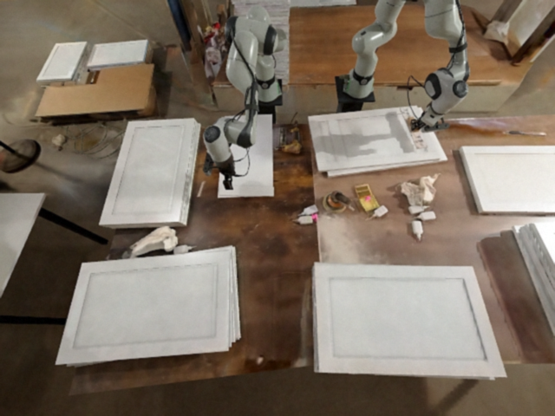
[INFO] straight-line distance the panel near [152, 190] to the white cabinet door near [377, 126]: 1.3 meters.
[INFO] true distance the surface at [130, 148] to the white rag near [157, 239]: 0.6 meters.
[INFO] the surface at [536, 126] observed depth: 1.5 meters.
[INFO] depth to the panel near [152, 190]: 1.3 meters.
[INFO] the surface at [458, 178] z-depth: 1.4 meters.
[INFO] the surface at [55, 384] camera range: 1.8 meters.
[INFO] camera-to-white rag near [157, 239] distance: 1.2 meters.
